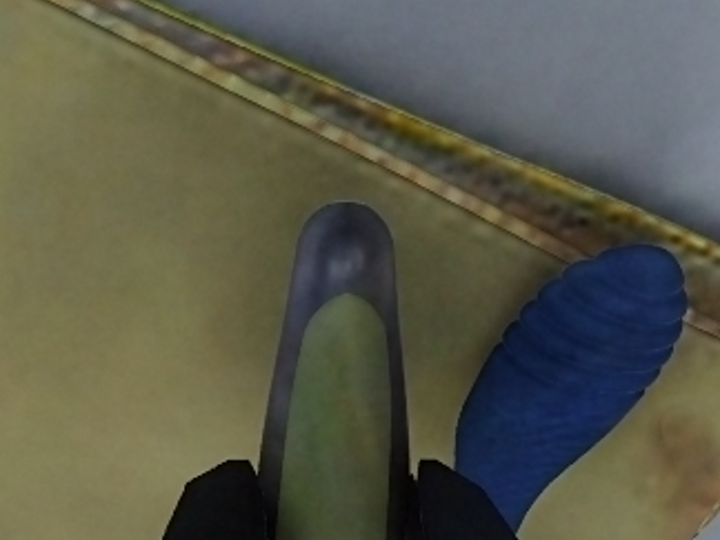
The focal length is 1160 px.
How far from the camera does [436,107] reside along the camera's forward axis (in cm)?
17.3

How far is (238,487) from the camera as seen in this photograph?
0.471 ft

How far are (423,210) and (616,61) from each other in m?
0.035

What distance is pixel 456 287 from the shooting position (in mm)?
174

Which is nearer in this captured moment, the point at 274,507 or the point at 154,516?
the point at 274,507

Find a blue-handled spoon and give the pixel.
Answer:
(527, 412)

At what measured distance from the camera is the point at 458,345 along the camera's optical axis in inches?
7.09

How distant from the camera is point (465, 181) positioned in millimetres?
174

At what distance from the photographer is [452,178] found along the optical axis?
173 mm

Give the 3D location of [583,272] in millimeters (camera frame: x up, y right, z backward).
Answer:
(0, 30, -160)

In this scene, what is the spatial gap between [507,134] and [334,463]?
0.206ft

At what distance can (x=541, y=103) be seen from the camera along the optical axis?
0.571 ft

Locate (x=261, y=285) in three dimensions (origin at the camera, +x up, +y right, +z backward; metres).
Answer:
(-0.002, -0.015, -0.173)

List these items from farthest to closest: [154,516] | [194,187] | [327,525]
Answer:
[154,516] → [194,187] → [327,525]

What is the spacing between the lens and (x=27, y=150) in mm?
159

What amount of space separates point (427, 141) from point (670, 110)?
3.7 cm

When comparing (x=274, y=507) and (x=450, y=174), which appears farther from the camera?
(x=450, y=174)

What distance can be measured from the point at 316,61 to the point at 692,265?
0.214 feet
